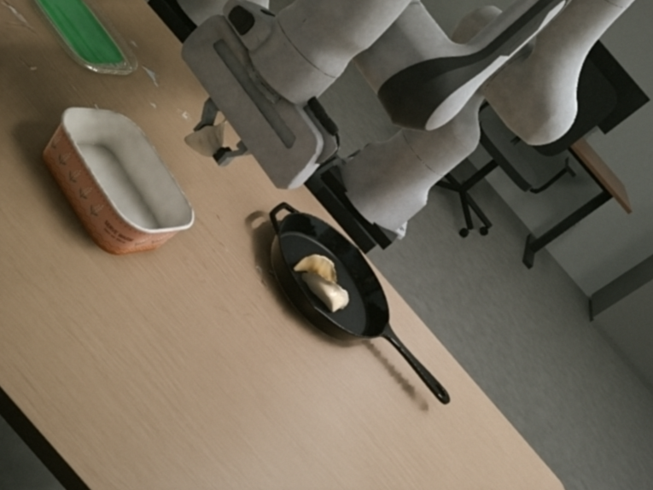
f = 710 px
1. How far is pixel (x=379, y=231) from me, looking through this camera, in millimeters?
~1249 millimetres.
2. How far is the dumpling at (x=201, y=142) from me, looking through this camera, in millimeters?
~783 millimetres.
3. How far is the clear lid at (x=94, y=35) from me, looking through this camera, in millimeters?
~981 millimetres.
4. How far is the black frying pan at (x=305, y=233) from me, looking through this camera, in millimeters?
~1059 millimetres.
